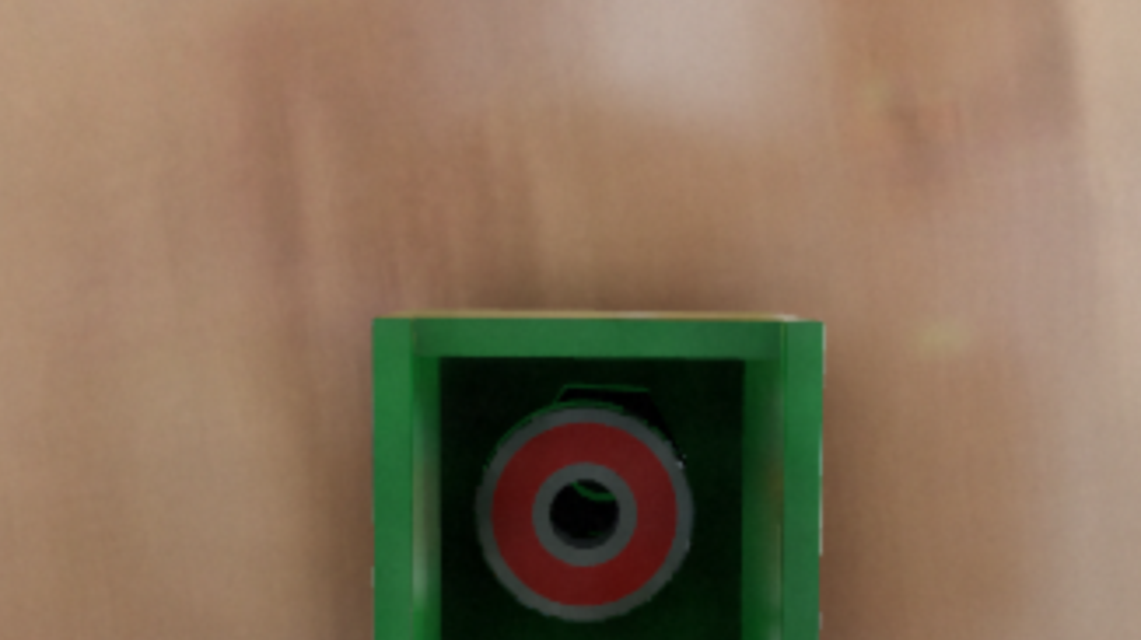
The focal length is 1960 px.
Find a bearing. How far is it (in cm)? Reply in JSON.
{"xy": [649, 533], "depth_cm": 16.9}
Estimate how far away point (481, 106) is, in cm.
18.0
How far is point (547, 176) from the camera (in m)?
0.181
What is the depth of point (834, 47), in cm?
18.2
